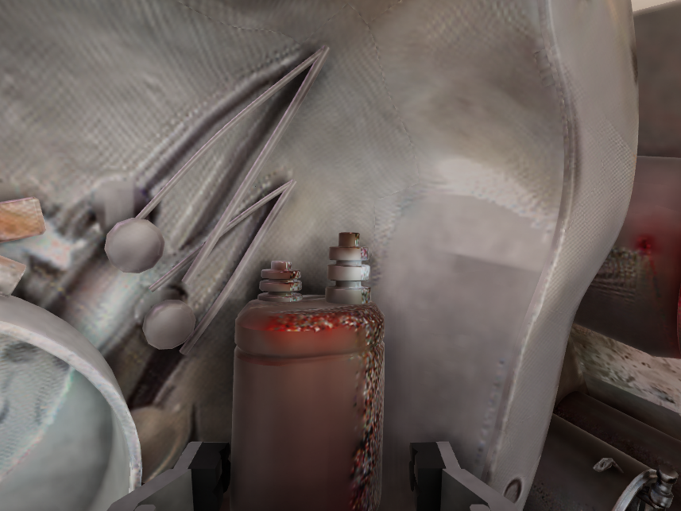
<question>Which is farther out, point [253, 81] or the reddish-brown solenoid near [306, 357]?</question>
<answer>Point [253, 81]</answer>
<question>Tell me the distance from the viewpoint to the orange-brown rectangular block near [9, 218].</question>
<answer>4.8 inches</answer>
<question>Give me the depth of point [477, 195].</question>
<answer>6.6 inches</answer>
<question>In this photo, does point [197, 146] lie less than 2.7 inches from the point the shot was taken from?</question>
<answer>No</answer>
<question>Q: distance between the orange-brown rectangular block near [9, 218] and point [477, 195]?</question>
<answer>6.5 inches</answer>
<question>Guess how far point [292, 302] is from the lens.</question>
<answer>6.5 inches</answer>
